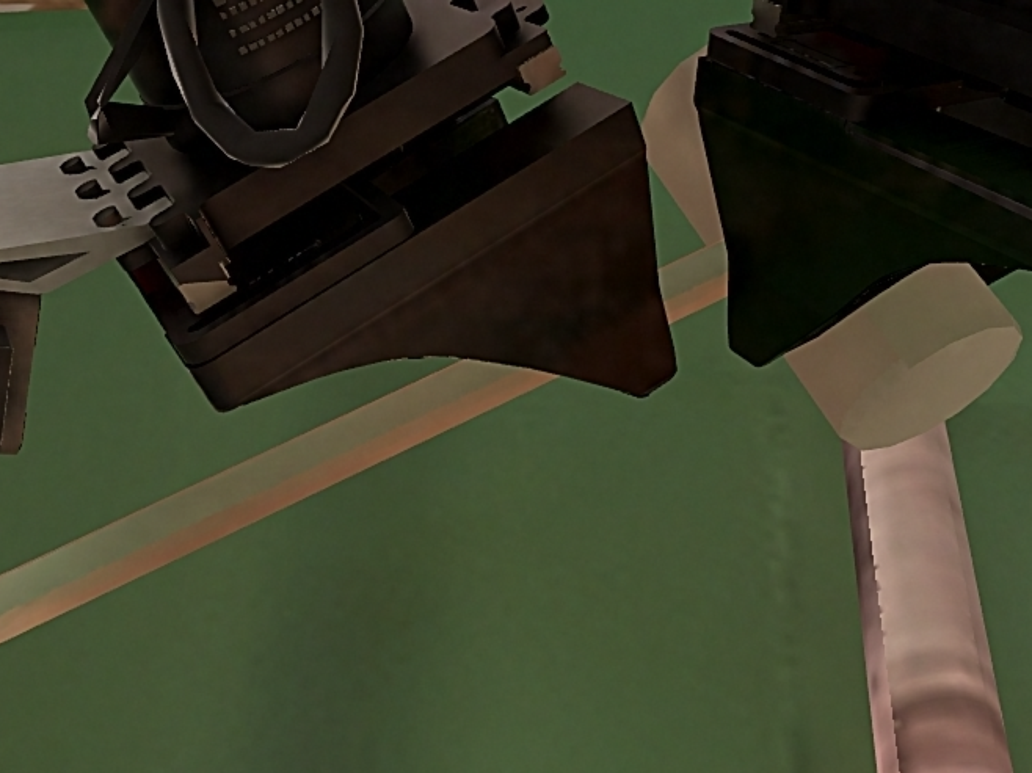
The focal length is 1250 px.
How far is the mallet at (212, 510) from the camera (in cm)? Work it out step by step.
Physical span ≈ 1.4 cm
Endpoints: (199, 483), (224, 535)
Span in the image = √((224 - 199)² + (535 - 483)²) = 58 px
Depth = focal length · physical span / span in the image = 1250 · 1.4 / 58 = 30.2 cm
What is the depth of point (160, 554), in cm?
28.8
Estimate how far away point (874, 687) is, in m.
0.349
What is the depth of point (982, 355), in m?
0.298
